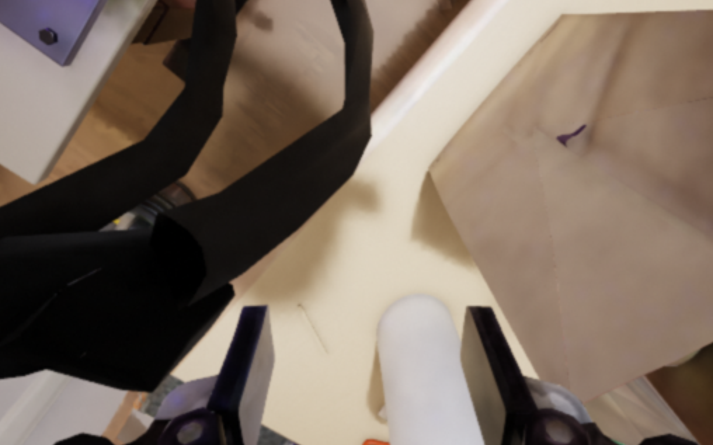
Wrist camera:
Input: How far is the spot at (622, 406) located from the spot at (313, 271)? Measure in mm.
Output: 417 mm
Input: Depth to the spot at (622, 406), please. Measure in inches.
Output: 9.5 in
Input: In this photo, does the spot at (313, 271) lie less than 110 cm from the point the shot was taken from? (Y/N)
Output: Y
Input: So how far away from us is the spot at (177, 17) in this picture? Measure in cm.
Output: 81.2 cm
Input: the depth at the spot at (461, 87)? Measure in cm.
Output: 49.6 cm
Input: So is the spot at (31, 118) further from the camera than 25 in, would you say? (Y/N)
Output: N
